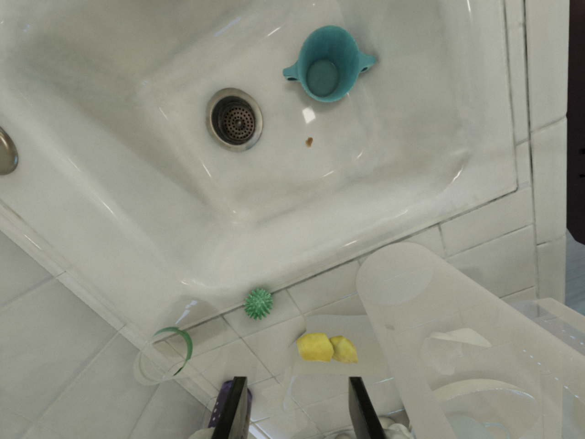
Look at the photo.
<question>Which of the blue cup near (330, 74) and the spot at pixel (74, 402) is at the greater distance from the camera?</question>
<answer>The blue cup near (330, 74) is further away.</answer>
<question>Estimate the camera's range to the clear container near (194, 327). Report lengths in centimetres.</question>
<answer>Depth: 30.2cm.</answer>
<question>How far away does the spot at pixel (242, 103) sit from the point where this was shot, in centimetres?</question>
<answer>About 40.3cm.</answer>
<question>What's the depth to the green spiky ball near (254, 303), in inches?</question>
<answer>10.2in.</answer>
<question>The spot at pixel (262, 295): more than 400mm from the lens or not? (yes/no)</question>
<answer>No</answer>
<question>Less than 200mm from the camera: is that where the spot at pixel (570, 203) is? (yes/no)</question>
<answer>No</answer>
